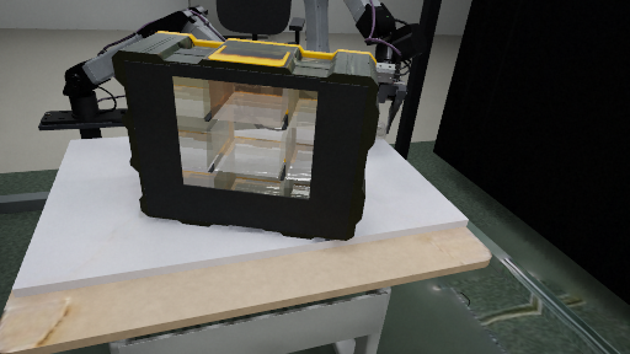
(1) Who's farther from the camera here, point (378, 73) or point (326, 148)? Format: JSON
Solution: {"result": "point (378, 73)"}
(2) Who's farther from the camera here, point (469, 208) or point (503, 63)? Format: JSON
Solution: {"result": "point (469, 208)"}
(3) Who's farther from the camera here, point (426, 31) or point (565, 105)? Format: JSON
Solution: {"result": "point (426, 31)"}
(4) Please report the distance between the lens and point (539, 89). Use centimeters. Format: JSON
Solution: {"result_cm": 162}
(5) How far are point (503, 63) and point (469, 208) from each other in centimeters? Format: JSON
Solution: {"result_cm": 71}
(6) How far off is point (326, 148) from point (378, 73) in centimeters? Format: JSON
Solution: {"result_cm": 31}
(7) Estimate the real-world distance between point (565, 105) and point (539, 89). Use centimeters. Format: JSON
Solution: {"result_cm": 12}
